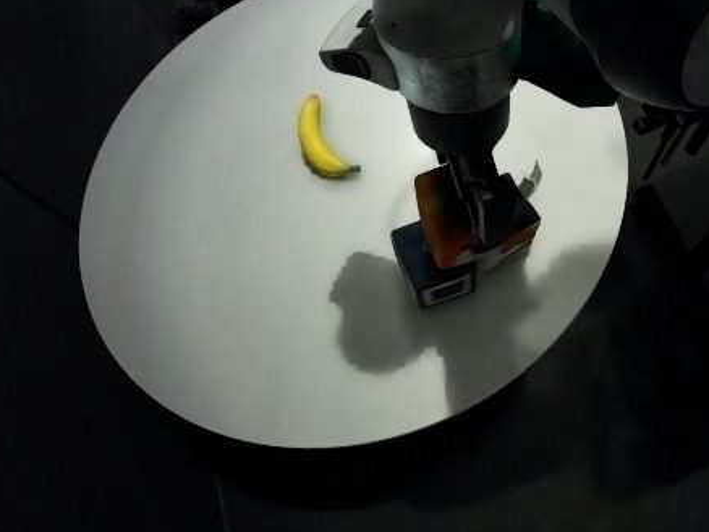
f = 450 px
How far into the scene is the yellow banana located at (306, 123), counting from the camera? Around 65.2 centimetres.
What is the distance between the camera and the point at (345, 451)? Around 118.8 centimetres.
I want to know how far the patterned cube located at (418, 259) is from the yellow banana located at (306, 123). Around 30.6 centimetres.
